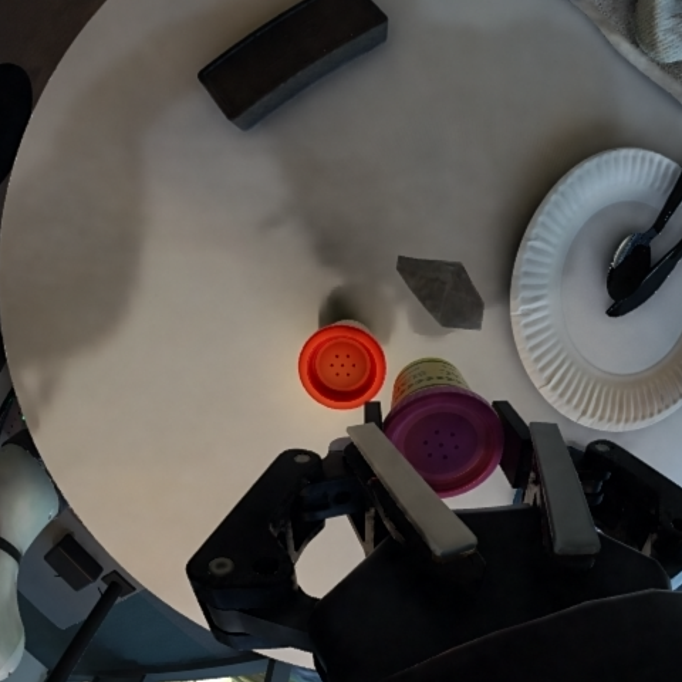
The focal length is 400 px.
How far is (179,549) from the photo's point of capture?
1.135 ft

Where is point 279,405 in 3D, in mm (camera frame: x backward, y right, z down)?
(-296, -47, 49)

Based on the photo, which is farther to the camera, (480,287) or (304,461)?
(480,287)

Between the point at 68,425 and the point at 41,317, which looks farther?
the point at 68,425

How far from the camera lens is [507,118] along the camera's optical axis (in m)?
0.232

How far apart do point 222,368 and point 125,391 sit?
99 mm

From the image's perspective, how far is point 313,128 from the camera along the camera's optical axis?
0.809ft

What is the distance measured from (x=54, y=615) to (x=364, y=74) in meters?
1.444

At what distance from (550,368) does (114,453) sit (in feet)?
1.261

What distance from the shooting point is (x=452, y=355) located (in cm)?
27.5

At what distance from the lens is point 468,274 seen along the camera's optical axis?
0.261 m

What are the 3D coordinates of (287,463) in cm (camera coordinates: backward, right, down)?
(-11.2, -1.6, 3.6)

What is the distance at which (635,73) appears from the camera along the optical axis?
20.5 centimetres

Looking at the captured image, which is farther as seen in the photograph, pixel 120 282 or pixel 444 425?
pixel 120 282

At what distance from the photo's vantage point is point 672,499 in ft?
0.252

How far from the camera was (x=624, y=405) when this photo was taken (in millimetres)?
258

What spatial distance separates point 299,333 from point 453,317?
11.0 cm
